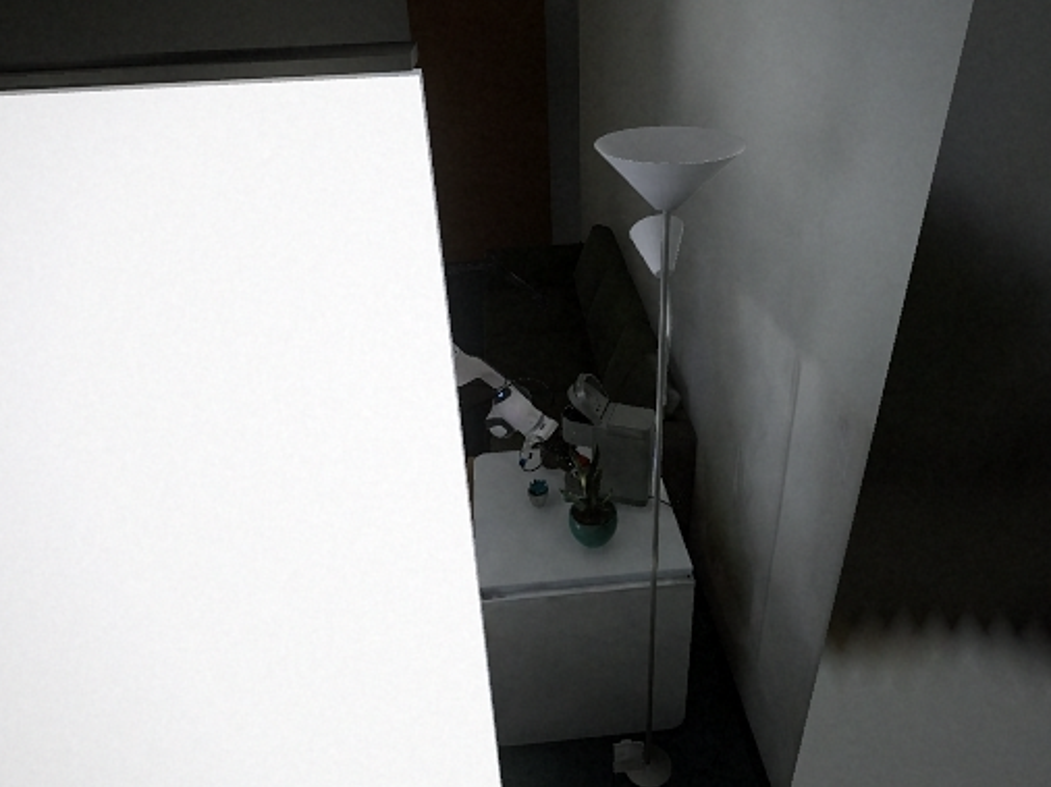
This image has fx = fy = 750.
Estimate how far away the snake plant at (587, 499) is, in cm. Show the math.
Physical size ≈ 27.1 cm
Edge pixels: (576, 457), (601, 547)
Size in the image = √((601 - 576)² + (547 - 457)²) = 93 px
Depth = focal length · physical size / size in the image = 750 · 27.1 / 93 = 218.5 cm
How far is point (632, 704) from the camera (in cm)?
228.0
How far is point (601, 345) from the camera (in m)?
3.38
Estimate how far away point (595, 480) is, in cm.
213.9
